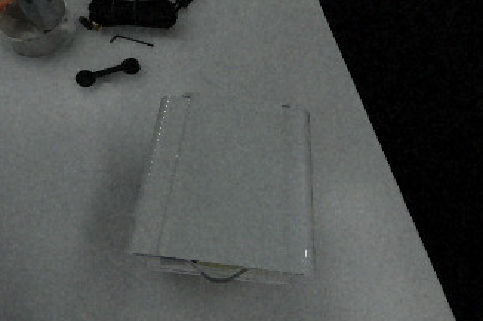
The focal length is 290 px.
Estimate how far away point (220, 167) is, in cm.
19.1
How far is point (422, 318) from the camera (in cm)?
27.6
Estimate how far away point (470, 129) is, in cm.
127.4
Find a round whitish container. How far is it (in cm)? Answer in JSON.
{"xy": [54, 24], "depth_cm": 41.5}
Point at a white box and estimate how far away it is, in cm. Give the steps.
Location: (258, 201)
Edges: (218, 282), (236, 97)
Apparent span = √((236 - 218)² + (282 - 97)²) = 186 px
True span ≈ 12.7 cm
Distance from the camera = focal length × true span / apparent span = 290 × 12.7 / 186 = 19.8 cm
